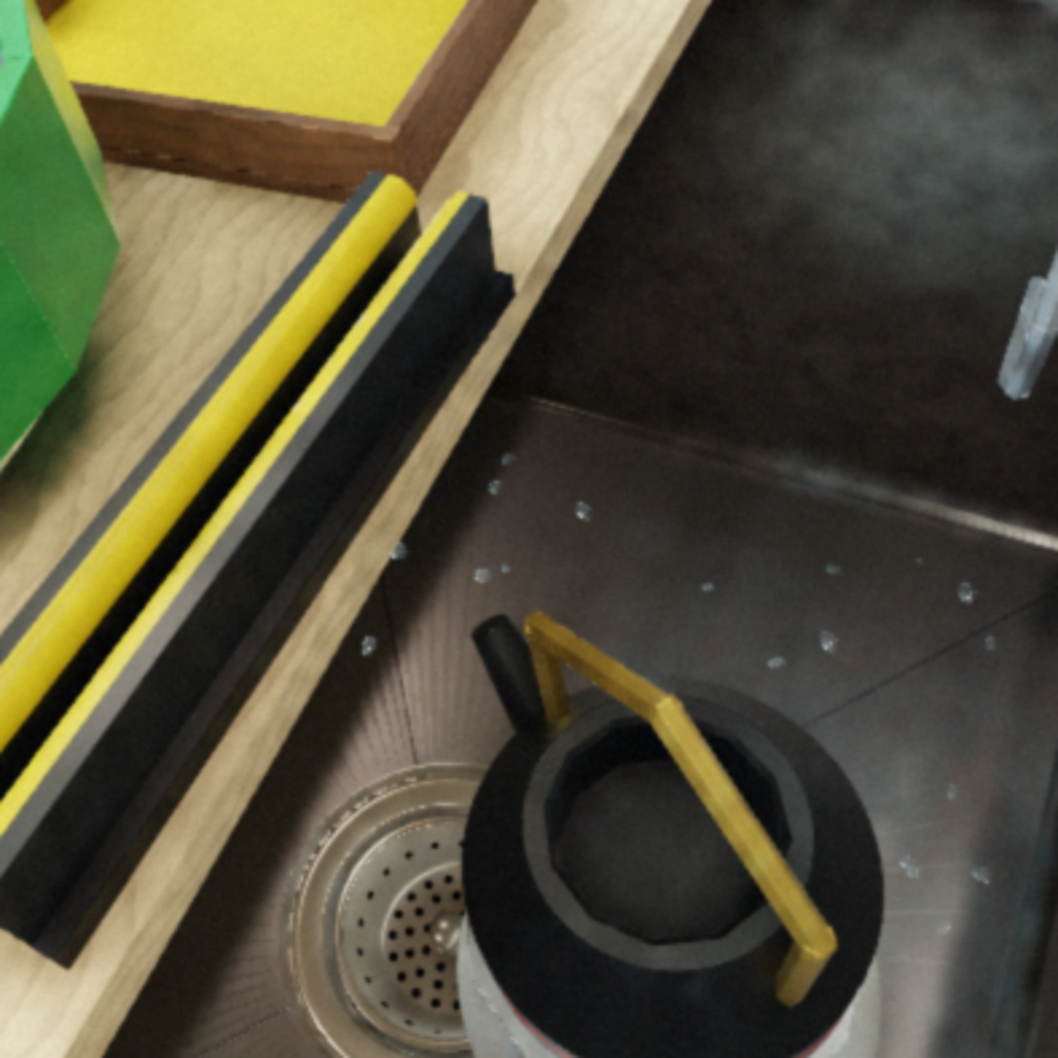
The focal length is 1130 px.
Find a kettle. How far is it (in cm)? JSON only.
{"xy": [761, 906], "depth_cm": 24.0}
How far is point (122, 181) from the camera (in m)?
0.27
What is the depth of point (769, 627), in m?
0.43
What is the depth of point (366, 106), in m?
0.27
